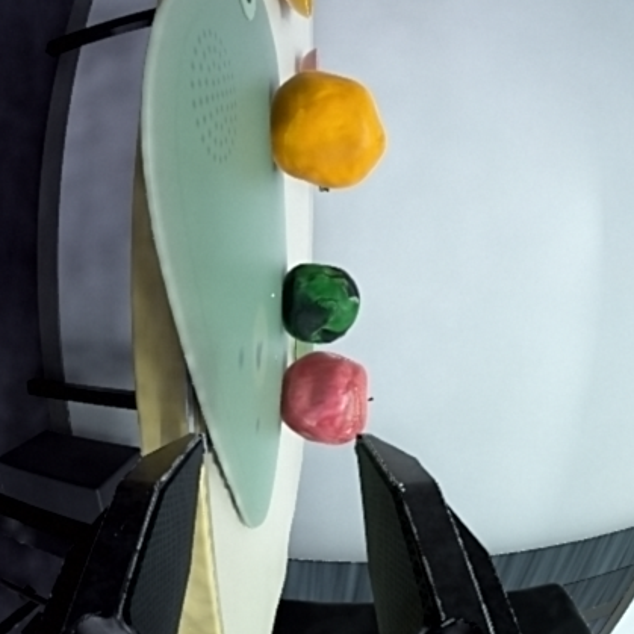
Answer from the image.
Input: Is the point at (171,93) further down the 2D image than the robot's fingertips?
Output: no
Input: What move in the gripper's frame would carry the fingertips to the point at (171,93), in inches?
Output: 0.9 inches to the left, 3.1 inches up, 0.4 inches forward
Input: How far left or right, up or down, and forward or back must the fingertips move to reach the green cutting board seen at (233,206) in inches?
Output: 0.6 inches to the left, 1.9 inches up, 2.1 inches forward
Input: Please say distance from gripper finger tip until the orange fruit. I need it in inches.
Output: 5.3 inches
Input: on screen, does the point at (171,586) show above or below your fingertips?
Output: below
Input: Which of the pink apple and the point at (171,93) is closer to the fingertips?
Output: the point at (171,93)
